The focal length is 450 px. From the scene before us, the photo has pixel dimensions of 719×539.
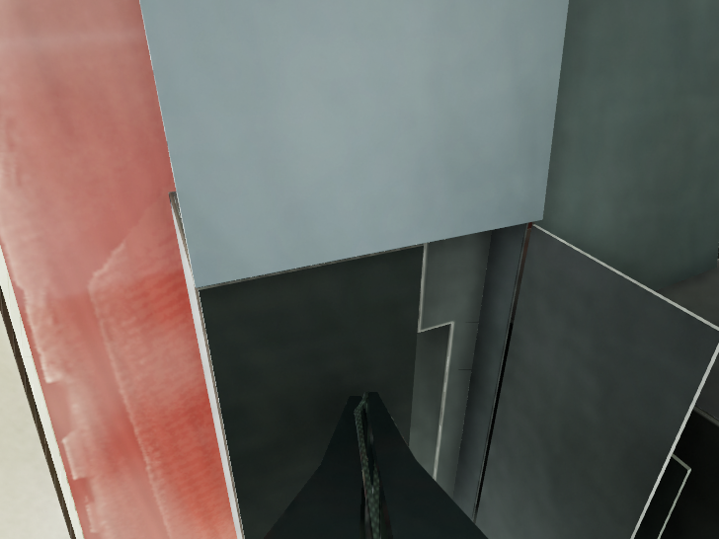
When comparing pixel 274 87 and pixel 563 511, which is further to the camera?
pixel 563 511

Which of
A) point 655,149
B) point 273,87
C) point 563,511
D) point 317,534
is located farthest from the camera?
point 655,149

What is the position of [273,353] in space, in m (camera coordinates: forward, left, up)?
(0.110, 0.021, -0.021)

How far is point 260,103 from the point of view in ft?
0.279

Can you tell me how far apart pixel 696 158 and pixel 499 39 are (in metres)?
0.111

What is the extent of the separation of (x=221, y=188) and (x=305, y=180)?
1.7 centimetres

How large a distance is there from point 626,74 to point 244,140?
126 millimetres

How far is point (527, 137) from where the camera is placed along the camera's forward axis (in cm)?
11.5

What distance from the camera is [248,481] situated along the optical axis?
12.5cm

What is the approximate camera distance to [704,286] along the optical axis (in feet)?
0.561

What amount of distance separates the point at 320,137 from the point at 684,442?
0.420 ft

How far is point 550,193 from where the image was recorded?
0.140m

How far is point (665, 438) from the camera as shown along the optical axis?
0.096m

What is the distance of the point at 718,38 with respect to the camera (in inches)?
6.18

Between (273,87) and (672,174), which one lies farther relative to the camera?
(672,174)

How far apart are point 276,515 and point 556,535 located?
86 millimetres

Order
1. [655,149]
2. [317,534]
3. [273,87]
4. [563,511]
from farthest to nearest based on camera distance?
[655,149] → [563,511] → [273,87] → [317,534]

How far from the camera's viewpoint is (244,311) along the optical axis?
0.102 meters

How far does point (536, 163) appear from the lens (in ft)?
0.391

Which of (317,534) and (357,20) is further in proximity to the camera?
(357,20)

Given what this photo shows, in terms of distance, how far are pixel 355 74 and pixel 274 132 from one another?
20mm

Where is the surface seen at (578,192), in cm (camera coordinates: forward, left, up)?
(14.5, -7.0, 2.5)

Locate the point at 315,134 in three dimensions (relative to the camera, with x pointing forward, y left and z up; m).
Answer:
(0.092, 0.009, 0.027)
